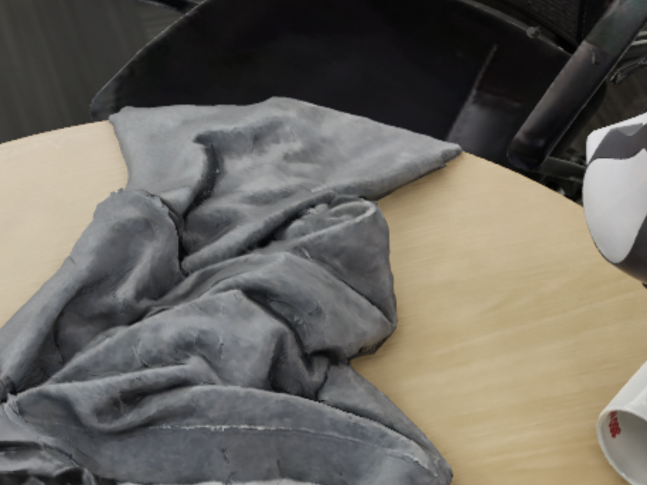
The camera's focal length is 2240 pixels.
Point (351,481) from the grey cloth at (122,390), distance? (in feet)

0.6 ft

Quick one: point (634,184) or point (286,323), which is farther out from the camera?

point (286,323)

Compare point (513,98) with point (101,431): which one is closer to the camera?

point (101,431)

